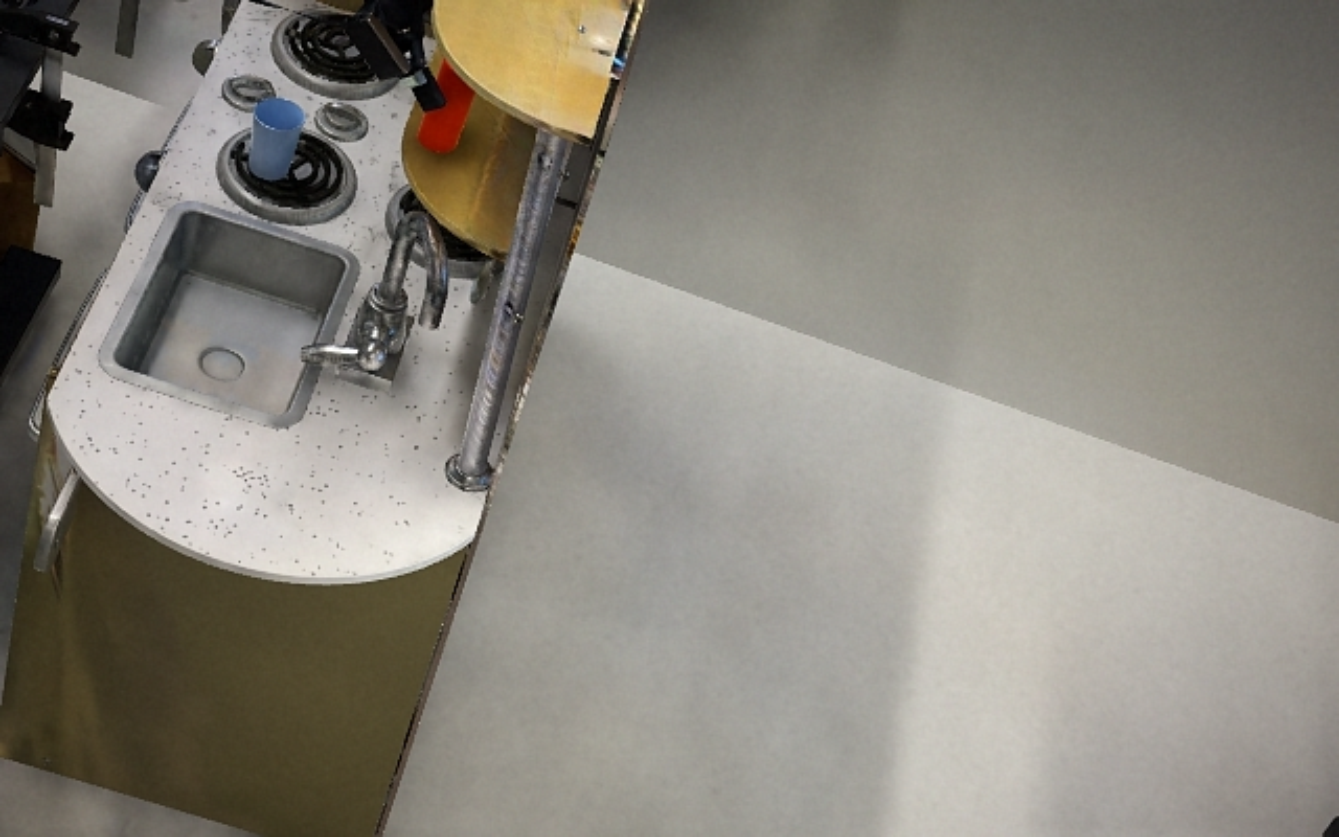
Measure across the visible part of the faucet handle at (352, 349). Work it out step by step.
True size ≈ 7.8 cm
Edges: (301, 349), (388, 349)
Apparent size = 388 - 301 = 87 px
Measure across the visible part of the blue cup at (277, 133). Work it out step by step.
True size ≈ 7.6 cm
Edges: (272, 179), (281, 98)
Apparent size = sqrt((281 - 272)^2 + (179 - 98)^2) = 81 px
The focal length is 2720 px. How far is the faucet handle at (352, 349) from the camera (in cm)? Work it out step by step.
Distance = focal length * true size / apparent size = 2720 * 7.8 / 87 = 243.9 cm
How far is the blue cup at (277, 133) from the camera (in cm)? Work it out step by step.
Distance = focal length * true size / apparent size = 2720 * 7.6 / 81 = 255.2 cm
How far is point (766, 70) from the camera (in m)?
3.89
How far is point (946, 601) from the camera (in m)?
3.24
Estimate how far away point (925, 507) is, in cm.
334.5
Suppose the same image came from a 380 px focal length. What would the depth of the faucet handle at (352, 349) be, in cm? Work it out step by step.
Distance = focal length * true size / apparent size = 380 * 7.8 / 87 = 34.1 cm
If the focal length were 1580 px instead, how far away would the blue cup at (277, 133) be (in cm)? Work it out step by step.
Distance = focal length * true size / apparent size = 1580 * 7.6 / 81 = 148.2 cm
